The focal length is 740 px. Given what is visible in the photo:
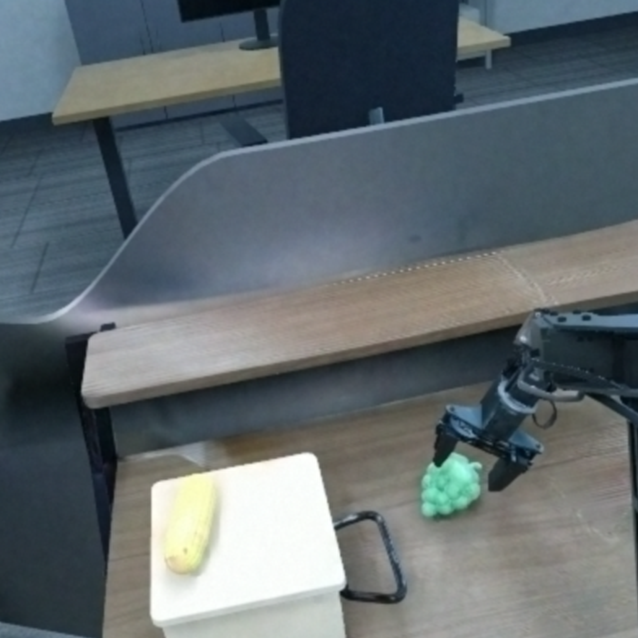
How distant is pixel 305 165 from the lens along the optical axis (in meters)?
0.88

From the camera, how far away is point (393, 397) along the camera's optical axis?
1083 mm

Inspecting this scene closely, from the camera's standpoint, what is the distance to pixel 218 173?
2.860 feet

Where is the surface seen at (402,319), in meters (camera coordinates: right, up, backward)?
(0.094, -0.001, -0.836)

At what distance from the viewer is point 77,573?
1369 millimetres

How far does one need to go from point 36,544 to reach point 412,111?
1.33 m

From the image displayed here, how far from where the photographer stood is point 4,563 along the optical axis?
1.41 meters

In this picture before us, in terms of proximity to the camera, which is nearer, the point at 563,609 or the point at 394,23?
the point at 563,609

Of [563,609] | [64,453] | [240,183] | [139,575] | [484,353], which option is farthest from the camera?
[64,453]

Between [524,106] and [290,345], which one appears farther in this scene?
[524,106]

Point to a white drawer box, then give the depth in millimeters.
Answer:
(214, 622), 589 millimeters

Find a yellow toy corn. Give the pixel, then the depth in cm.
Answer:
(187, 559), 58.1 cm

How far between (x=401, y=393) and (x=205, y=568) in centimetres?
53.2

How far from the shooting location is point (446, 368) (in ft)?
3.52

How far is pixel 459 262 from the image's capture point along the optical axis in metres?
0.93

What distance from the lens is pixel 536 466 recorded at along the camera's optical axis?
2.631 feet

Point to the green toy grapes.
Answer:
(446, 484)

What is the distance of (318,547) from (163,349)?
329 millimetres

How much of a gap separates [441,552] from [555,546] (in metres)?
0.11

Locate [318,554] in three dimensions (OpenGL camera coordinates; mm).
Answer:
(-1, -187, -601)
